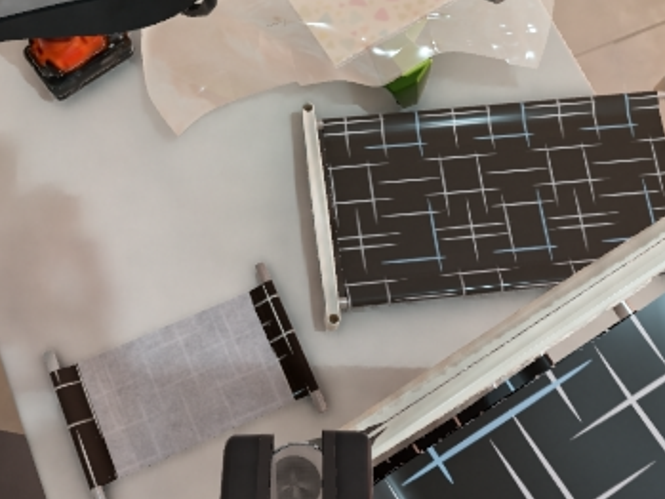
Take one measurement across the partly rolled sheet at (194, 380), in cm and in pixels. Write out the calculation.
Physical size ≈ 25.9 cm
Edges: (70, 432), (297, 338)
Size in pixels = sqrt((297 - 70)^2 + (432 - 338)^2) = 246 px
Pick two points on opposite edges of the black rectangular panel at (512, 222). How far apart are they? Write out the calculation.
Physical size ≈ 22.4 cm
Edges: (498, 104), (520, 289)
Size in pixels = sqrt((520 - 498)^2 + (289 - 104)^2) = 186 px
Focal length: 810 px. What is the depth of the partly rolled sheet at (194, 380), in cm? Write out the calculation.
Distance from the camera = focal length * physical size / size in pixels = 810 * 25.9 / 246 = 85.3 cm
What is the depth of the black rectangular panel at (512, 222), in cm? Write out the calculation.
Distance from the camera = focal length * physical size / size in pixels = 810 * 22.4 / 186 = 97.5 cm
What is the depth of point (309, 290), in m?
0.913
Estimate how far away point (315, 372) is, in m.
0.888
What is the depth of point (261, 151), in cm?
96.0
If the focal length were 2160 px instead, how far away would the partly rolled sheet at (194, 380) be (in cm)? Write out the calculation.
Distance from the camera = focal length * physical size / size in pixels = 2160 * 25.9 / 246 = 227.4 cm
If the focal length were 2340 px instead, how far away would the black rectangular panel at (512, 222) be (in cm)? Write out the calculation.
Distance from the camera = focal length * physical size / size in pixels = 2340 * 22.4 / 186 = 281.8 cm
